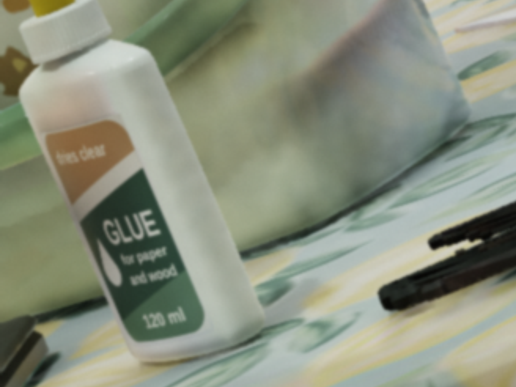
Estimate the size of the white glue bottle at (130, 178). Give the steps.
Real size: about 10.3 cm
Edges: (75, 51), (206, 353)
Apparent size = sqrt((206 - 75)^2 + (353 - 51)^2) = 329 px
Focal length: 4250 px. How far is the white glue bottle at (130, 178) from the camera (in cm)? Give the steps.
Depth = focal length * real size / apparent size = 4250 * 10.3 / 329 = 133.1 cm
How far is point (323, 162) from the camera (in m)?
1.49
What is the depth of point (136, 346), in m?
1.36
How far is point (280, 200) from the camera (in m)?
1.49
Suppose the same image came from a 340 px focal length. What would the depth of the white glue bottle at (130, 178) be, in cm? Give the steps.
Depth = focal length * real size / apparent size = 340 * 10.3 / 329 = 10.6 cm
